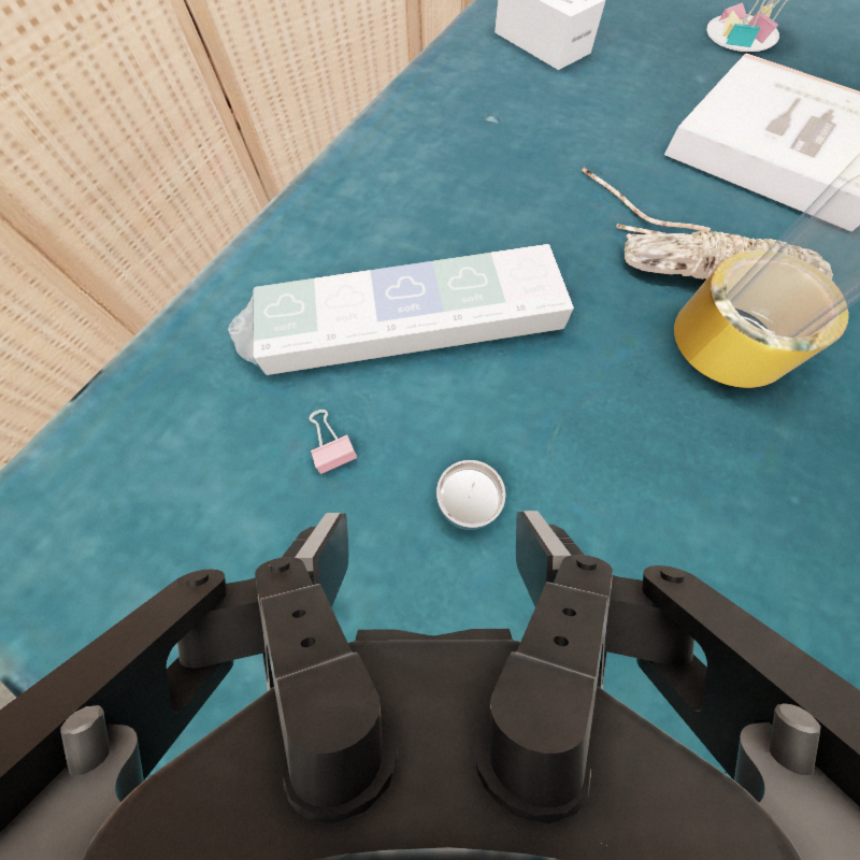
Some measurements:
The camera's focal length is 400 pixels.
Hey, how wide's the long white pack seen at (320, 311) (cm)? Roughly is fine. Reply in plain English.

From the image, the width of the long white pack seen at (320, 311) is estimated at 8 centimeters.

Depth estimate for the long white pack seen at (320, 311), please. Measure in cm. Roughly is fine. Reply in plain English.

From the viewpoint of this photo, the long white pack seen at (320, 311) is 36 centimeters away.

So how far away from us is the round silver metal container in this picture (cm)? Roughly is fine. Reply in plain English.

By my estimate, the round silver metal container is 32 centimeters from the camera.

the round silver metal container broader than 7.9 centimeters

no

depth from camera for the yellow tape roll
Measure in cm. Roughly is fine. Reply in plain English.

In camera coordinates, the yellow tape roll has a depth of 32 centimeters.

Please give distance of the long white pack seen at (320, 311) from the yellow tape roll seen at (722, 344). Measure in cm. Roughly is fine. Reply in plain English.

The long white pack seen at (320, 311) and the yellow tape roll seen at (722, 344) are 33 centimeters apart.

